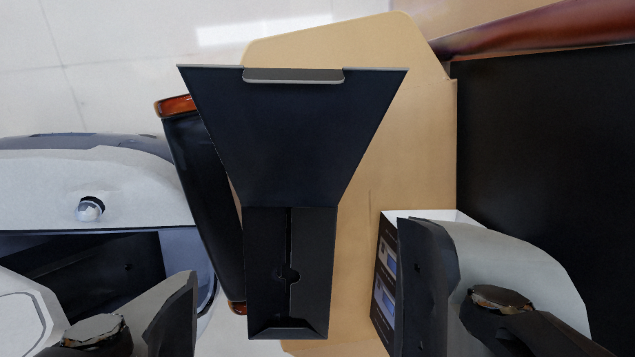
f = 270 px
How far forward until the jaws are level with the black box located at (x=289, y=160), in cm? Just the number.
9.0

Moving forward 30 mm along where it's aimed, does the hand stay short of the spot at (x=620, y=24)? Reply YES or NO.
YES.

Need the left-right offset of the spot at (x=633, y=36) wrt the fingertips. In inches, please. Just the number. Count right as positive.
+7.2

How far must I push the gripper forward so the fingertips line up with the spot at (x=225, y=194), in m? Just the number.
0.356

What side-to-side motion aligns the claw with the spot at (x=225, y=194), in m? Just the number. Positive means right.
-0.111

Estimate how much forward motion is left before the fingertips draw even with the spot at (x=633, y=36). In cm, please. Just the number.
5.3

